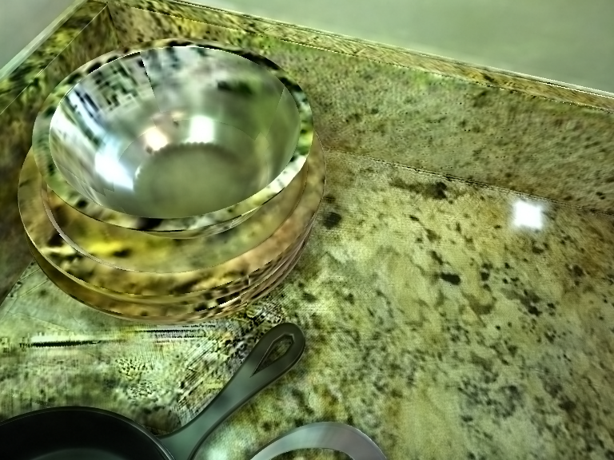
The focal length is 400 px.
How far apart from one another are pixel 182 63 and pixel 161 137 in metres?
0.049

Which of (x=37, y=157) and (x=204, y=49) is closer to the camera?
(x=37, y=157)

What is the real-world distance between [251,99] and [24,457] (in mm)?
248

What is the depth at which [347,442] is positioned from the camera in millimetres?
241

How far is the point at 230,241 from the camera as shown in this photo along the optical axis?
0.766 feet

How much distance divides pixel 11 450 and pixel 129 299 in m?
0.108

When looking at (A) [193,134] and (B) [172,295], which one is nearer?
(B) [172,295]

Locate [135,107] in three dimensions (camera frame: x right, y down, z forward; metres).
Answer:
(-0.107, -0.077, 0.247)

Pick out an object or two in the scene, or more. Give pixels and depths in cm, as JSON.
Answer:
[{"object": "silver metal bowl", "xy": [209, 126], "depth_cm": 26.7}, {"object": "grinding blade", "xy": [309, 436], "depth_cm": 24.0}, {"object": "small black skillet", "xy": [63, 425], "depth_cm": 22.1}]

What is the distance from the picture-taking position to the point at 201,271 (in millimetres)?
216

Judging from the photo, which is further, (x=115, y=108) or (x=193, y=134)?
(x=193, y=134)

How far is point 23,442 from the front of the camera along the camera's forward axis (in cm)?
22.0

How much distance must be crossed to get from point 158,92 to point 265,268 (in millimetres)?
133

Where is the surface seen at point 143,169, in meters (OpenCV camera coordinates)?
(-0.104, -0.038, 0.252)

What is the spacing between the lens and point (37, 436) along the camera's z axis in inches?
8.71

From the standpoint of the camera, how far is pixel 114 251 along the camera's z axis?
22.3 cm

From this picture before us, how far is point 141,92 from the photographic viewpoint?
0.803 feet

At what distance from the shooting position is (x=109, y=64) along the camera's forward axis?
0.225m
